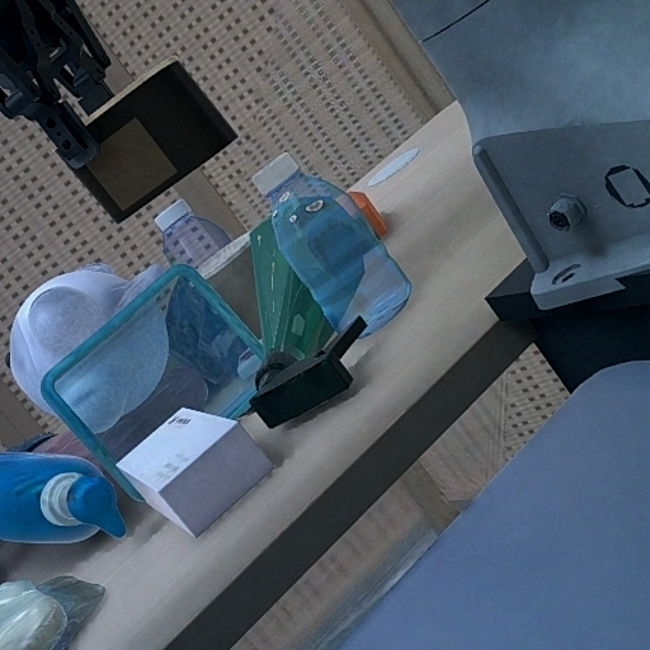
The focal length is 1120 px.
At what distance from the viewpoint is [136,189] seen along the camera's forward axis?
2.316 feet

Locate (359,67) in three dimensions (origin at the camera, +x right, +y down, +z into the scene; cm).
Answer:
(5.1, -37.5, 163.1)

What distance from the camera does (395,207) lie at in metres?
1.076

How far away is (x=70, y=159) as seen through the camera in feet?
2.262

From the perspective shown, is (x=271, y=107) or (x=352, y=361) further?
(x=271, y=107)

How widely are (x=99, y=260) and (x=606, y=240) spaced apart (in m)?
1.471

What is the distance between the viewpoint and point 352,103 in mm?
1672

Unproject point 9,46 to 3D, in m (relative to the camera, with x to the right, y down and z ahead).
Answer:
(-0.191, -0.169, 0.679)

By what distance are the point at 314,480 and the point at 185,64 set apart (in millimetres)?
1310

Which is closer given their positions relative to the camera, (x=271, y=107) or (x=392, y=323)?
(x=392, y=323)

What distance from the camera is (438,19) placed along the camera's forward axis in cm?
53.6

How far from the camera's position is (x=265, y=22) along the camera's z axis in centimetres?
166.4

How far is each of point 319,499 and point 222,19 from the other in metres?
1.267

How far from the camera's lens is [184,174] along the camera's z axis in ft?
2.289

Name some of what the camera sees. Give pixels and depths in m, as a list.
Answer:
- clear bottle [347,269]: 0.737 m
- white cardboard box [187,460]: 0.636 m
- black tin [165,142]: 0.691 m

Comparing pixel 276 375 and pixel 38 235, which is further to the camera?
pixel 38 235

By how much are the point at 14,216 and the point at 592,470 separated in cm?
166.0

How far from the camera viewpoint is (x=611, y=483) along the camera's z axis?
335mm
